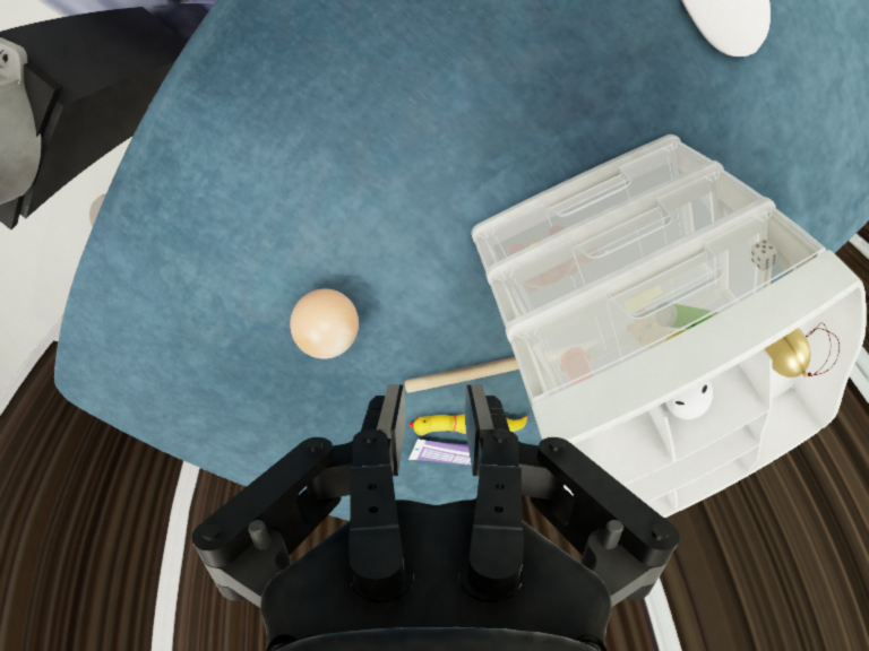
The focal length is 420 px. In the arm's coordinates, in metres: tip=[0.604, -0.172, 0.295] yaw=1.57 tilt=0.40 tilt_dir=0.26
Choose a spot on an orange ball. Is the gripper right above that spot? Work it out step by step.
Orange ball: at (319, 324)
Spot straight below the gripper: (407, 200)
Offset right in the image ≈ -0.079 m
Offset up in the image ≈ -0.078 m
Image right, in the arm's axes = (cos(yaw), sin(yaw)) = (cos(1.57), sin(1.57)) = (0.001, 1.000)
Image up, in the arm's axes = (-sin(yaw), cos(yaw)) = (-1.000, 0.001)
Move = offset right * image right + offset up * image up = -0.079 * (0.001, 1.000) + (-0.078) * (-1.000, 0.001) = (0.078, -0.079) m
New position = tip + move = (0.604, -0.172) + (0.078, -0.079) = (0.682, -0.251) m
Length of the move = sqrt(0.078^2 + (-0.079)^2) = 0.111 m
Lined up (within 0.02 m)? 0.111 >= 0.02, so no
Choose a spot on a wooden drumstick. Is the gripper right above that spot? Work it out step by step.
Wooden drumstick: at (453, 379)
Spot straight below the gripper: (407, 200)
Offset right in the image ≈ 0.041 m
Offset up in the image ≈ -0.212 m
Image right, in the arm's axes = (cos(yaw), sin(yaw)) = (cos(1.57), sin(1.57)) = (0.001, 1.000)
Image up, in the arm's axes = (-sin(yaw), cos(yaw)) = (-1.000, 0.001)
Move = offset right * image right + offset up * image up = 0.041 * (0.001, 1.000) + (-0.212) * (-1.000, 0.001) = (0.212, 0.041) m
New position = tip + move = (0.604, -0.172) + (0.212, 0.041) = (0.816, -0.131) m
Length of the move = sqrt(0.212^2 + 0.041^2) = 0.216 m
Lined up (within 0.02 m)? 0.216 >= 0.02, so no
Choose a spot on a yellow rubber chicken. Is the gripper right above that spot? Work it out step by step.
Yellow rubber chicken: at (447, 423)
Spot straight below the gripper: (407, 200)
Offset right in the image ≈ 0.036 m
Offset up in the image ≈ -0.295 m
Image right, in the arm's axes = (cos(yaw), sin(yaw)) = (cos(1.57), sin(1.57)) = (0.001, 1.000)
Image up, in the arm's axes = (-sin(yaw), cos(yaw)) = (-1.000, 0.001)
Move = offset right * image right + offset up * image up = 0.036 * (0.001, 1.000) + (-0.295) * (-1.000, 0.001) = (0.295, 0.036) m
New position = tip + move = (0.604, -0.172) + (0.295, 0.036) = (0.899, -0.136) m
Length of the move = sqrt(0.295^2 + 0.036^2) = 0.297 m
Lined up (within 0.02 m)? 0.297 >= 0.02, so no
